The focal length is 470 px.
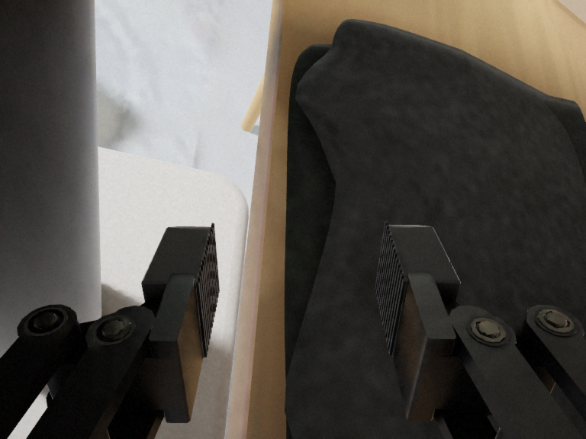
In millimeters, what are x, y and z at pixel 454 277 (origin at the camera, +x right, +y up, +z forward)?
(25, -9, 74)

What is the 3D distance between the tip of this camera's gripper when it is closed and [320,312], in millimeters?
30

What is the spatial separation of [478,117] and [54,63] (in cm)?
13.4

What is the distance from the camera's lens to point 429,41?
17.6cm

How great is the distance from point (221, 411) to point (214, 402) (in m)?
0.013

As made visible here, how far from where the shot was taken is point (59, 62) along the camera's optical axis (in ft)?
0.433

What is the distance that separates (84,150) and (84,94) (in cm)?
3.3

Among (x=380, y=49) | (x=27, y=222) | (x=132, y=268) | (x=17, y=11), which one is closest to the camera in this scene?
(x=17, y=11)

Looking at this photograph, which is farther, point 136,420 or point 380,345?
point 380,345

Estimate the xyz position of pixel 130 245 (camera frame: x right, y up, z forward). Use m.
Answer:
(-0.205, -0.033, 0.596)

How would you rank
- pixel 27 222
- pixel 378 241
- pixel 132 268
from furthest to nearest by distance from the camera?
pixel 132 268 → pixel 27 222 → pixel 378 241

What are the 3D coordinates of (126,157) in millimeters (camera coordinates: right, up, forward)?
(-226, 84, 642)

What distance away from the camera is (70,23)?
12.7 centimetres

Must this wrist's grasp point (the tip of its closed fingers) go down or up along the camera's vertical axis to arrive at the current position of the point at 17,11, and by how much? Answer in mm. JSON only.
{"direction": "up", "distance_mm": 53}

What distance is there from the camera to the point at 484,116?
0.165 meters

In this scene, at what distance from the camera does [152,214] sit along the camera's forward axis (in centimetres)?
62.2

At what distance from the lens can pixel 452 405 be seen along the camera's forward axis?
0.070 metres

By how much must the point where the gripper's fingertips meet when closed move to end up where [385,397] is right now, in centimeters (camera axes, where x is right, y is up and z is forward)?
(2.1, -3.6, 1.9)

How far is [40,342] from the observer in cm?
6.3

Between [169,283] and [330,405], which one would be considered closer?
[169,283]

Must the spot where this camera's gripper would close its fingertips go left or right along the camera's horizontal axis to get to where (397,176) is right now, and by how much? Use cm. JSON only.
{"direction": "right", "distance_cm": 3.0}

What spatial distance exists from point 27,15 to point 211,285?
77 mm

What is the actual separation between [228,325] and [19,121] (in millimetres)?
496

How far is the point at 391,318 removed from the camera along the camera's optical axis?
8.2 cm

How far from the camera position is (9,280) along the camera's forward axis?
0.217 meters

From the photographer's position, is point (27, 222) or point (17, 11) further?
point (27, 222)

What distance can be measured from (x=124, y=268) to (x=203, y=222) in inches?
4.64
